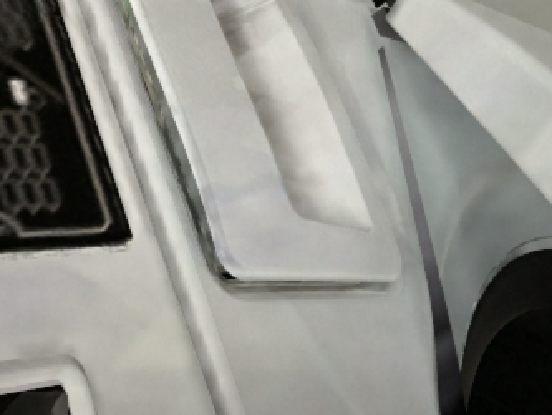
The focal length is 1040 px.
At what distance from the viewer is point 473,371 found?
45.9 cm

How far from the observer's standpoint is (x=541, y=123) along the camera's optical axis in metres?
0.38

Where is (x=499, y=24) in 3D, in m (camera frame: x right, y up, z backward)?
(0.094, 0.077, -0.431)

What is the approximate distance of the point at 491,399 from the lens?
67.0cm

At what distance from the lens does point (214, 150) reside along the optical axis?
32.3 cm

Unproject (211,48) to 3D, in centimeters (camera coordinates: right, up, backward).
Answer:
(-2.2, 5.3, -35.0)

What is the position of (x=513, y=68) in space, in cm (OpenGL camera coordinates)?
(9.1, 5.3, -39.4)

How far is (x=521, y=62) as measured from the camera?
39.1cm

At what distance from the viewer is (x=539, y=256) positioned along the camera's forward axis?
54.2 cm

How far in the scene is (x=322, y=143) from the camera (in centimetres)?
38.4

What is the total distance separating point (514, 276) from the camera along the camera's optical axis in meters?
0.51

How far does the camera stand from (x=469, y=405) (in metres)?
0.82
